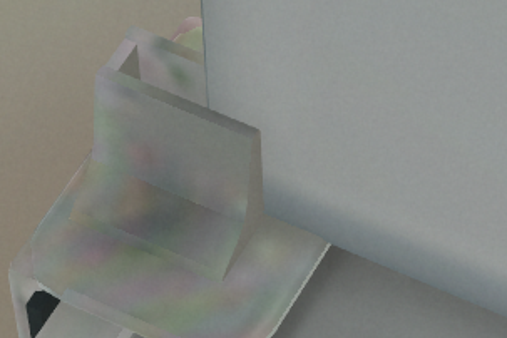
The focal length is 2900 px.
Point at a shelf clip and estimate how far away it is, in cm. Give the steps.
Pixel: (209, 278)
Edge pixels: (75, 170), (309, 276)
Span in pixels = sqrt((309 - 75)^2 + (276 - 170)^2) = 257 px
Real span ≈ 3.8 cm
Depth = focal length * real span / span in pixels = 2900 * 3.8 / 257 = 42.9 cm
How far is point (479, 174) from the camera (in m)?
0.379
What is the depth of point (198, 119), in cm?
39.5
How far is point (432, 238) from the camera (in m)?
0.396
